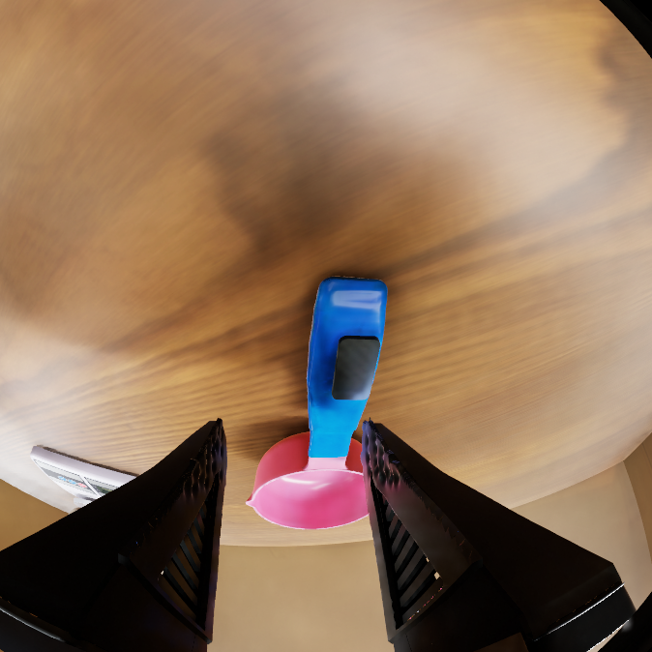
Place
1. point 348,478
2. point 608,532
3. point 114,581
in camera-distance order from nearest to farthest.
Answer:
point 114,581 < point 348,478 < point 608,532

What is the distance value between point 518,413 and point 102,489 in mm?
390

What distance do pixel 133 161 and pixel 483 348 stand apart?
144mm

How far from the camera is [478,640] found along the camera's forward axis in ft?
0.09

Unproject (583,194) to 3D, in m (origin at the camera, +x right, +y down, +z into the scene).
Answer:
(0.085, -0.043, 0.074)

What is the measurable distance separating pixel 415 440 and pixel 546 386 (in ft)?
0.29

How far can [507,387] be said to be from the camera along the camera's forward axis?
0.15 meters

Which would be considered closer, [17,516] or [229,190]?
[229,190]

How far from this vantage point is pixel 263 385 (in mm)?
138

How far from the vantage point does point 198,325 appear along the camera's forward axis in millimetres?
111

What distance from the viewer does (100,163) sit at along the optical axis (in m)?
0.07

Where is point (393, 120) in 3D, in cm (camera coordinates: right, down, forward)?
(1.7, -5.0, 6.5)

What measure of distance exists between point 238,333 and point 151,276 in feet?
0.13

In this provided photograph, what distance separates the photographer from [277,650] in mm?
423

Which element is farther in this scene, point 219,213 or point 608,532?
point 608,532

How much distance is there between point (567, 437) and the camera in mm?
218

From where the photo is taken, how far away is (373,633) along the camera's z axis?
1.303 feet
